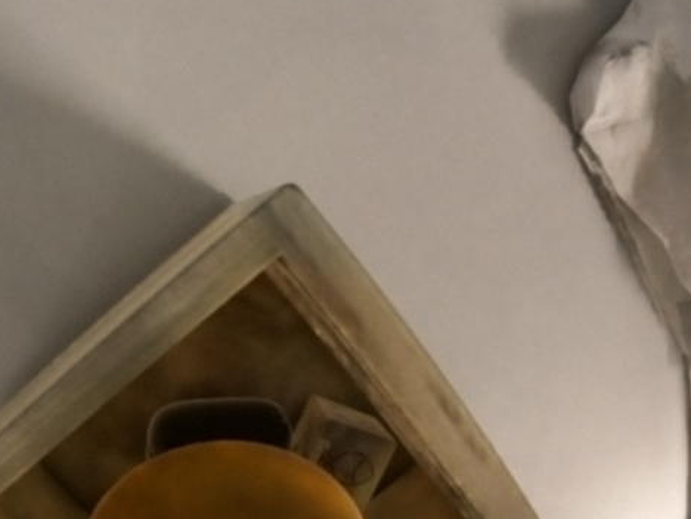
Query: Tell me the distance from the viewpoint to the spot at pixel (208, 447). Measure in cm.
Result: 13 cm
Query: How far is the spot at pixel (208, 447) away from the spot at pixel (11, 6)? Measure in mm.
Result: 201 mm
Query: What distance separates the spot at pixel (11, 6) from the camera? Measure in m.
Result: 0.21 m
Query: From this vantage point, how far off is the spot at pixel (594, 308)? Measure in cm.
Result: 29 cm
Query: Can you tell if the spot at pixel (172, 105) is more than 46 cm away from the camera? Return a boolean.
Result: false
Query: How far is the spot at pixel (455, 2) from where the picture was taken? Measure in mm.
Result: 260 mm
